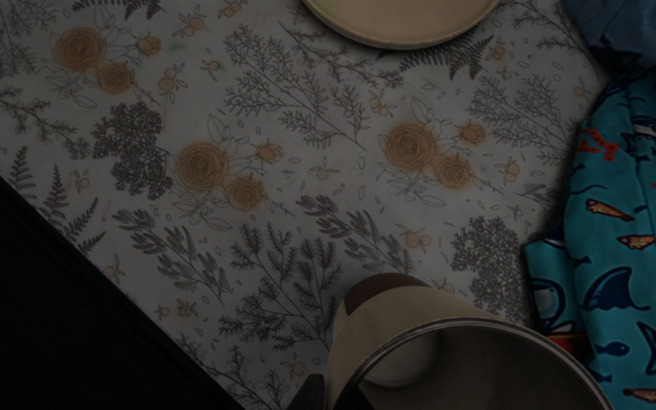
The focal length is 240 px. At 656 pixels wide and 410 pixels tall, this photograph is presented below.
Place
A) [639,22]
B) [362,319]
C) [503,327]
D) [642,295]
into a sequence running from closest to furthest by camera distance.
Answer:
[503,327] < [362,319] < [642,295] < [639,22]

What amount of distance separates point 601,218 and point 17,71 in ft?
1.51

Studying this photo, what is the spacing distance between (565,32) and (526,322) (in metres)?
0.26

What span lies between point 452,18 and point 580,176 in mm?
166

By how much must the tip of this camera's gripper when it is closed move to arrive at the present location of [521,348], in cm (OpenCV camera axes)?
(6.5, -0.9, -0.6)

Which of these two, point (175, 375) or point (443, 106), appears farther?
point (443, 106)

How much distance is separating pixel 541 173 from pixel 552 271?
8.2cm

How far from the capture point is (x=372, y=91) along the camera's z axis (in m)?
0.21

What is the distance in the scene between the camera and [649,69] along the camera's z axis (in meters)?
0.19

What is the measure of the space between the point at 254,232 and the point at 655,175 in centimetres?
28.2

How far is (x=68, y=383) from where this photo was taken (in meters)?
0.17

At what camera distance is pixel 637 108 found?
0.19 meters

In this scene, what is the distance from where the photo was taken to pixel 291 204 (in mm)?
192

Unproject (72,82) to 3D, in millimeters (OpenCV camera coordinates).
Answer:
(-211, -101, 198)

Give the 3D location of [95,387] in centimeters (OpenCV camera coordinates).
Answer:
(-16.7, 13.1, 17.2)

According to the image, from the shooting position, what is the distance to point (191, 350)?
177mm

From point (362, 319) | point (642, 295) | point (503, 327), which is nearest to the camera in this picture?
point (503, 327)

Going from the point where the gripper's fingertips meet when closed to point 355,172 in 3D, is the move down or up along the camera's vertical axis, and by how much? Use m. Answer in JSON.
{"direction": "up", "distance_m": 0.085}

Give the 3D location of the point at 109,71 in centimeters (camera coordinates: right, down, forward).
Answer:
(-18.3, -11.2, 20.1)

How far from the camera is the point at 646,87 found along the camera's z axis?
0.19m

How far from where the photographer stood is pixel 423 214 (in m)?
0.20

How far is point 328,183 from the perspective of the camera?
0.20 m

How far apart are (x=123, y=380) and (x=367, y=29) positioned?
0.33 meters

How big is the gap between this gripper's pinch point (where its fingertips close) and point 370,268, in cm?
10.7

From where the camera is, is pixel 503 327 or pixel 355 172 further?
pixel 355 172

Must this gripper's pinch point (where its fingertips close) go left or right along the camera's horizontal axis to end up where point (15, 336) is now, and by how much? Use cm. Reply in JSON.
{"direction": "left", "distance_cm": 22.9}
